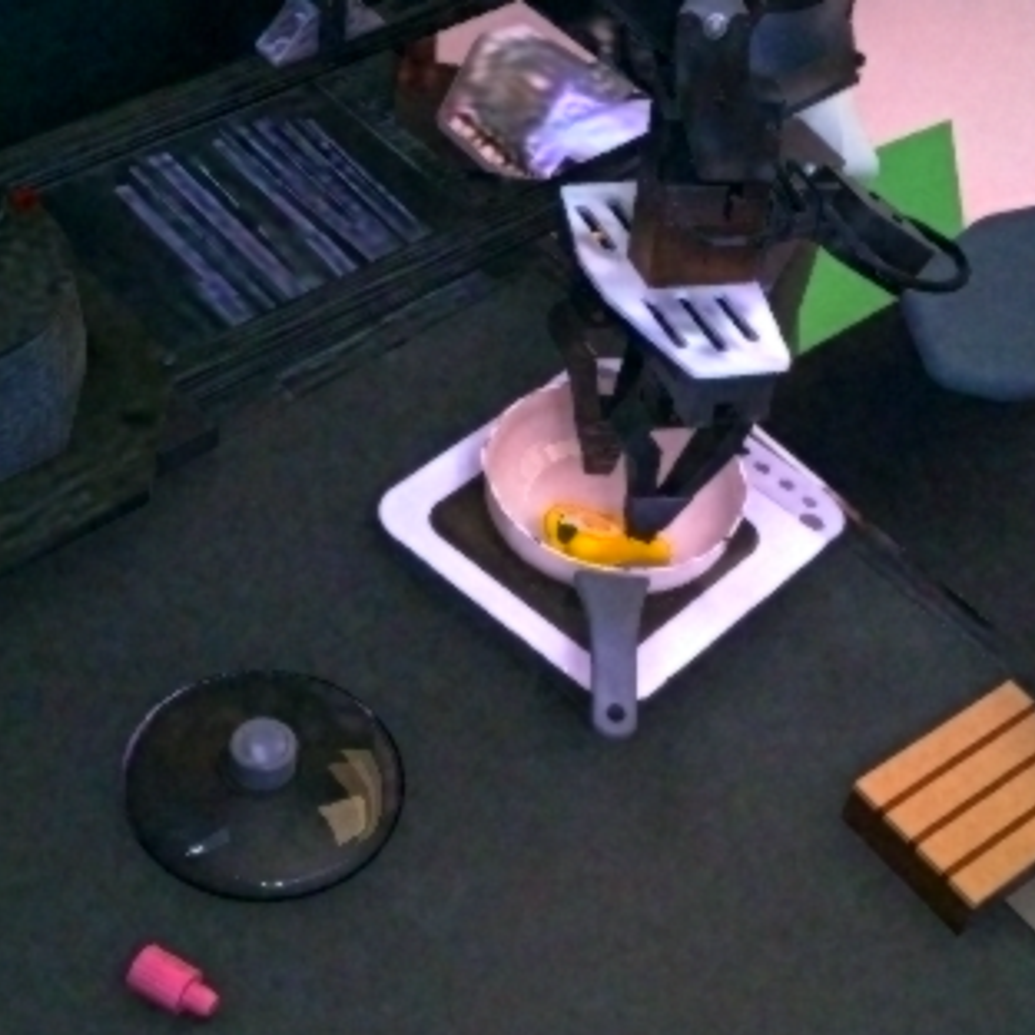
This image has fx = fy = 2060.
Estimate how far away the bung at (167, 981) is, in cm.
76.7
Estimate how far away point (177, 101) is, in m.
1.10
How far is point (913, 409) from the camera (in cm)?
139.4
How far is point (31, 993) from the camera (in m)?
0.77
